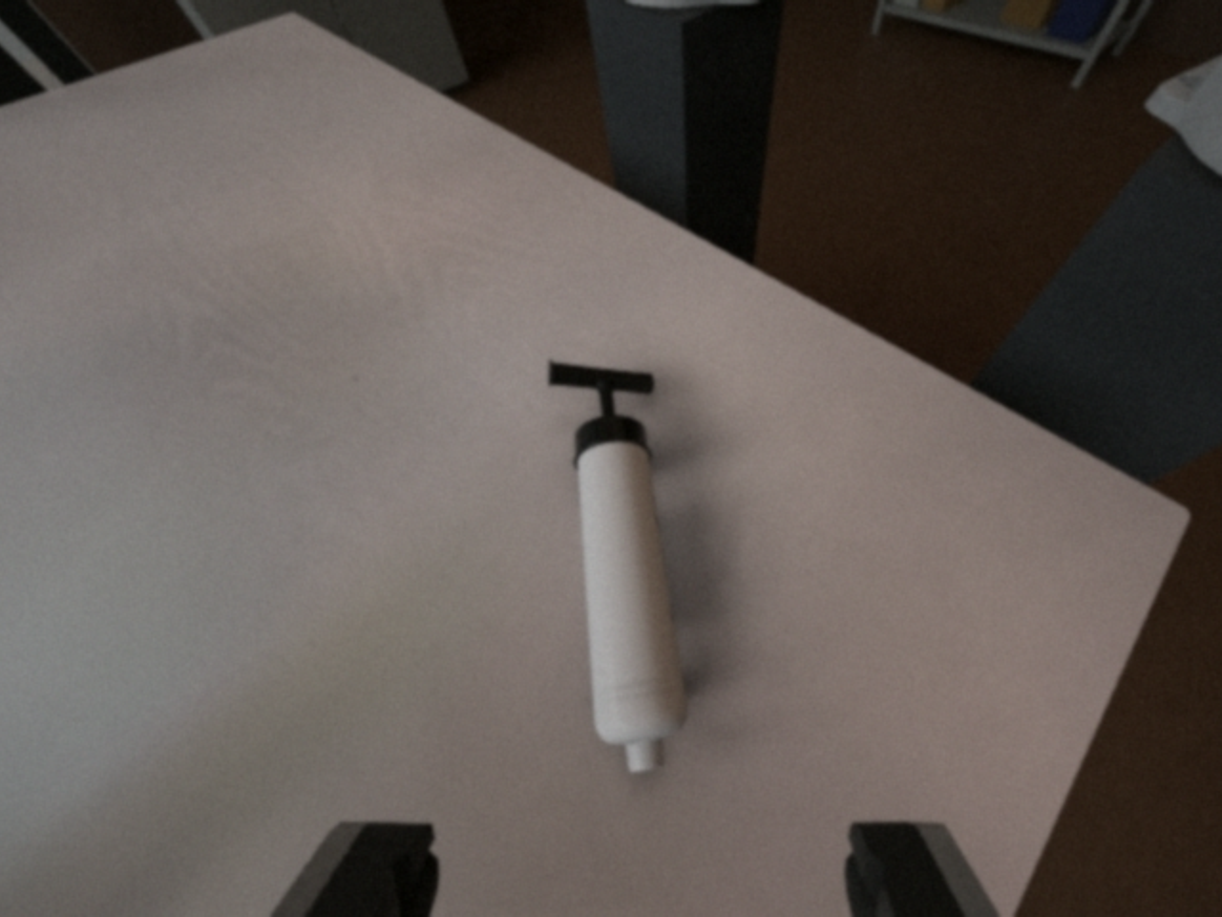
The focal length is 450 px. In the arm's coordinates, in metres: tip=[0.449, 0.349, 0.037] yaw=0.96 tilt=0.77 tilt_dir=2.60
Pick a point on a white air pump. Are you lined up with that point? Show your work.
White air pump: pixel (650, 665)
Spot straight below the gripper: (673, 779)
Offset right in the image ≈ -0.007 m
Offset up in the image ≈ 0.036 m
Image right, in the arm's axes = (cos(yaw), sin(yaw)) = (cos(0.96), sin(0.96)) = (0.574, 0.819)
Image up, in the arm's axes = (-sin(yaw), cos(yaw)) = (-0.819, 0.574)
Move = offset right · image right + offset up · image up = -0.007 · (0.574, 0.819) + 0.036 · (-0.819, 0.574) = (-0.034, 0.015) m
Goal = tip + move = (0.449, 0.349) + (-0.034, 0.015) = (0.415, 0.364) m
Length of the move = √((-0.034)² + 0.015²) = 0.037 m
Lined up (within 0.02 m)? 0.037 ≥ 0.02, so no
